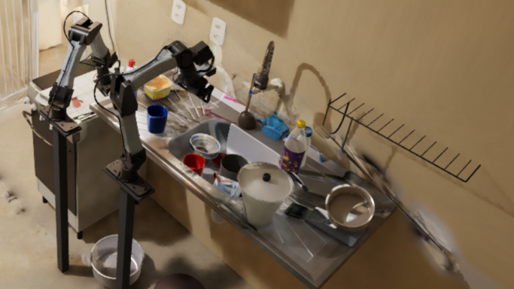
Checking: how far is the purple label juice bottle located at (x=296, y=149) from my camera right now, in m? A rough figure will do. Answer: 2.0
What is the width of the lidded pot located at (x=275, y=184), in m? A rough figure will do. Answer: 0.2
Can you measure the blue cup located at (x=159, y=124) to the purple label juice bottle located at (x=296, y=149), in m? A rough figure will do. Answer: 0.6
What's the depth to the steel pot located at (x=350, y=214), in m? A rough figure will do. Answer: 1.9
